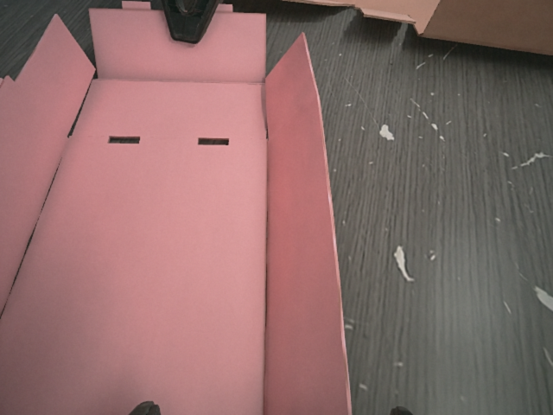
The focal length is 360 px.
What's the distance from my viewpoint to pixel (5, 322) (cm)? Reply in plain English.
Approximately 13 centimeters.
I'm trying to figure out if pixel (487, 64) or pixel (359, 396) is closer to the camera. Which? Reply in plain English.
The nearer one is pixel (359, 396).
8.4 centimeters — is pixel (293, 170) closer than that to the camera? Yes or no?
No.
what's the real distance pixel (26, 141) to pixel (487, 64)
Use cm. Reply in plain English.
About 26 centimeters apart.
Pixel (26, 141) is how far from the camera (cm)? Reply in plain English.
Pixel (26, 141) sits about 15 centimeters away.
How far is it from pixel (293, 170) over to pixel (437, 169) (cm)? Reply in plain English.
~8 centimeters
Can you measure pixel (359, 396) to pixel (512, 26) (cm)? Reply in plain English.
I get 21 centimeters.
